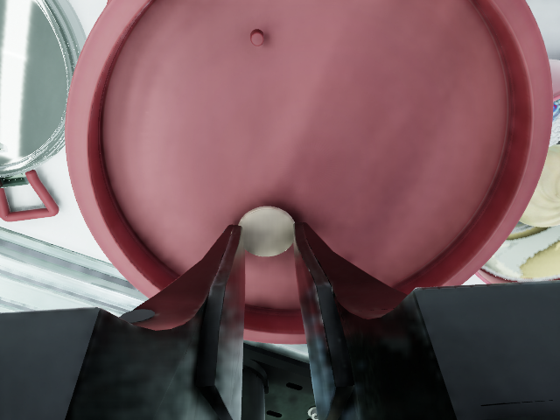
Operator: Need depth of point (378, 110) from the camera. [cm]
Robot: Looks like 13.3 cm.
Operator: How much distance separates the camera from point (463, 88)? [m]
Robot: About 0.131 m from the camera.
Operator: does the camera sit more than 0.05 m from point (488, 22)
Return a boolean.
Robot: true
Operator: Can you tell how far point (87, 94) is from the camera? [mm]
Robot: Roughly 112 mm from the viewpoint.
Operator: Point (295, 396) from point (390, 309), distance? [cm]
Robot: approx 35.1 cm
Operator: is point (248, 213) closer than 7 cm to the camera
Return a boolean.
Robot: false
